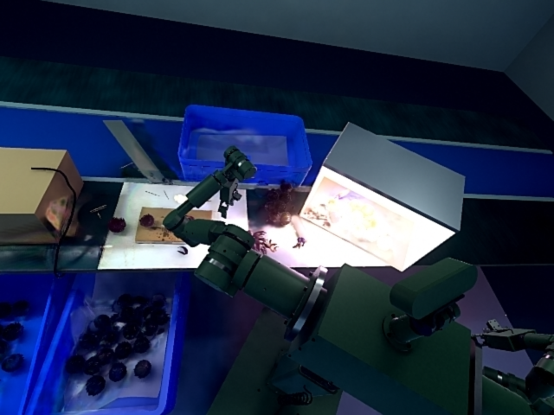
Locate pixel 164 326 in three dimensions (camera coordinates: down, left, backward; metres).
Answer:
(0.562, 0.533, -1.312)

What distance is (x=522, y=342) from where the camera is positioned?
78.0cm

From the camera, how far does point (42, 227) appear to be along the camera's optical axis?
3.368 ft

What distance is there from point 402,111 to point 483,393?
2058 millimetres

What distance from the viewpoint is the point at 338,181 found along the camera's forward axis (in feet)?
5.140

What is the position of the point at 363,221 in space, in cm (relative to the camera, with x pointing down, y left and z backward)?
(7.2, -43.5, -140.4)

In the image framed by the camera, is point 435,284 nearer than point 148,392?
Yes

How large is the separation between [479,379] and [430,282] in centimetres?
30.8

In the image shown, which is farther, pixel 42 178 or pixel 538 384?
pixel 42 178

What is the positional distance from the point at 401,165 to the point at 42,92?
6.470 ft

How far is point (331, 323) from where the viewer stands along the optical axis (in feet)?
1.791

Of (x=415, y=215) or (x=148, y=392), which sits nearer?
(x=148, y=392)

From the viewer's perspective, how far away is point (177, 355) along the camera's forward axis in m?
1.365

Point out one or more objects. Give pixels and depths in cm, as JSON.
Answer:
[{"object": "dark spiky ball", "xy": [97, 383], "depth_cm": 109.6}, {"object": "blue crate", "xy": [265, 173], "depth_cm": 139.7}]

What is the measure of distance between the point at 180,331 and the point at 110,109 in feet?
4.291

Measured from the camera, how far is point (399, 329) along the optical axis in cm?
52.6

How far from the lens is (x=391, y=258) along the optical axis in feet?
4.420

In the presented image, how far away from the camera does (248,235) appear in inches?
27.30
